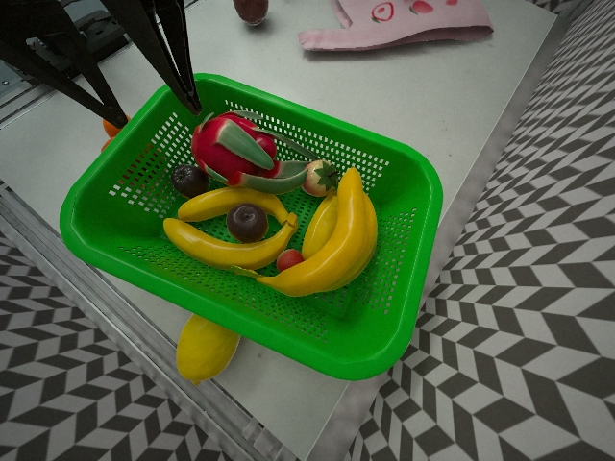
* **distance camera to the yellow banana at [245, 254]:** 24 cm.
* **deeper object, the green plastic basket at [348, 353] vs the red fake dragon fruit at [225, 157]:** The red fake dragon fruit.
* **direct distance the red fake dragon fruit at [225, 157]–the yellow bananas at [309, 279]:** 18 cm.
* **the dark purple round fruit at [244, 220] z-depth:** 23 cm.
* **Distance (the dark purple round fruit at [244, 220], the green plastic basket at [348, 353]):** 18 cm.
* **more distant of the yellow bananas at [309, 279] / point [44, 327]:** Point [44, 327].
